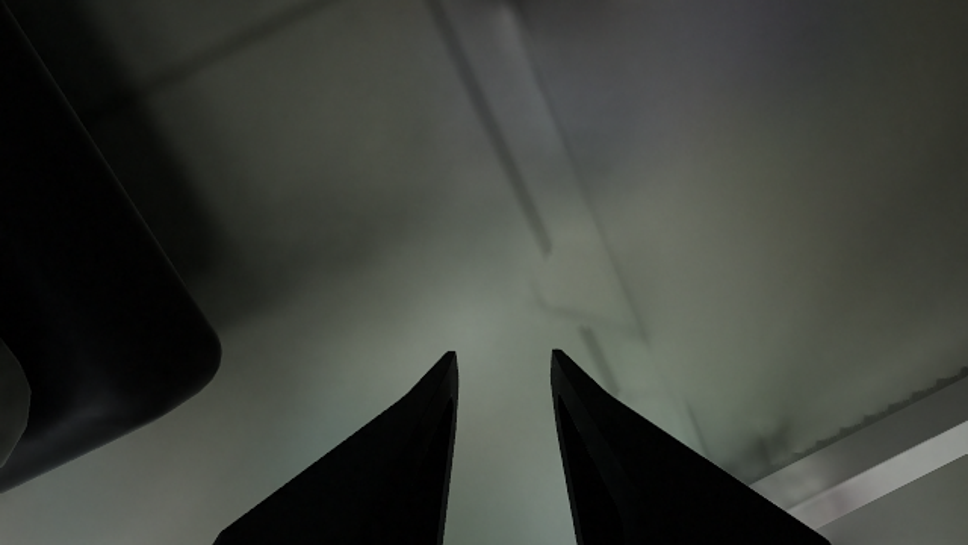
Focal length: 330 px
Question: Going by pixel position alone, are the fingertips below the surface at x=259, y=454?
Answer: No.

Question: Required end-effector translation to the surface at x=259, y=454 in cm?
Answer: Shift 17.9 cm to the left, 15.7 cm down and 6.8 cm forward.

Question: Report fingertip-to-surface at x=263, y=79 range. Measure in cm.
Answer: The gap is 23.8 cm.

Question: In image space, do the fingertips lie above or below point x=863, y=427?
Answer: In the picture, the fingertips are above point x=863, y=427.

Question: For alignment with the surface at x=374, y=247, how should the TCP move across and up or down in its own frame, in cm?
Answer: To line the gripper up with the surface at x=374, y=247 in its own frame, it should move 8.9 cm to the left and 1.1 cm down.

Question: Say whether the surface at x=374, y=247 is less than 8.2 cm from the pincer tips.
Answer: no

